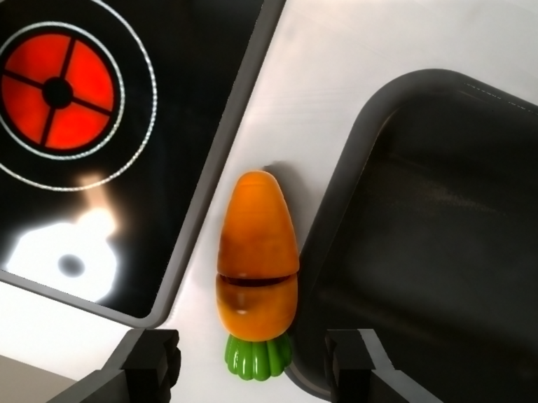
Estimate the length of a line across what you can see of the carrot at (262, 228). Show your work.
Actual span ≈ 3.0 cm
Endpoints: (222, 228), (293, 228)
Span in the image = 293 - 222 = 71 px
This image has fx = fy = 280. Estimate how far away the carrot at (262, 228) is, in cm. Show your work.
Distance from the camera = focal length × actual span / span in the image = 280 × 3.0 / 71 = 11.8 cm
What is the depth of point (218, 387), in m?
0.153
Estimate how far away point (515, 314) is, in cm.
21.5
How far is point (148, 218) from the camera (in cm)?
13.6
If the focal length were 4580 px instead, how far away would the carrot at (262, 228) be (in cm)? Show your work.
Distance from the camera = focal length × actual span / span in the image = 4580 × 3.0 / 71 = 193.5 cm
